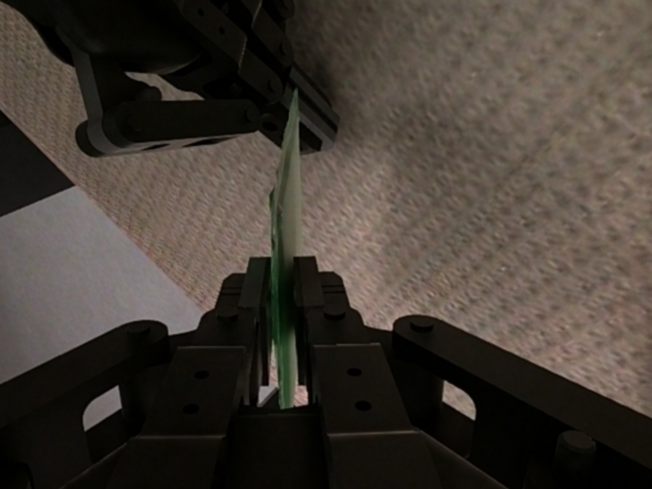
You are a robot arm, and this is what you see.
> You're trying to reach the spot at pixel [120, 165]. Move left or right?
Left, judging by the image.
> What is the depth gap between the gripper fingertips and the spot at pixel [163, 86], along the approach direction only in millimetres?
Close to 171 mm.
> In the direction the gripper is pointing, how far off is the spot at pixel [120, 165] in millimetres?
Close to 214 mm.
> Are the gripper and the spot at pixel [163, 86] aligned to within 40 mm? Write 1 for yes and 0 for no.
0
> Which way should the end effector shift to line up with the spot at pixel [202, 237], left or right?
The answer is left.
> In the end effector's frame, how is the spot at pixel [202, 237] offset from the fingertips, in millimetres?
Move 54 mm left, 42 mm down and 182 mm forward.
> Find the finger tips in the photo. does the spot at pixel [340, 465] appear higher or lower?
In the photo, the spot at pixel [340, 465] appears lower than the finger tips.
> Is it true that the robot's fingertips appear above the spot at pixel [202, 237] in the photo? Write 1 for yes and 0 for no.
0.
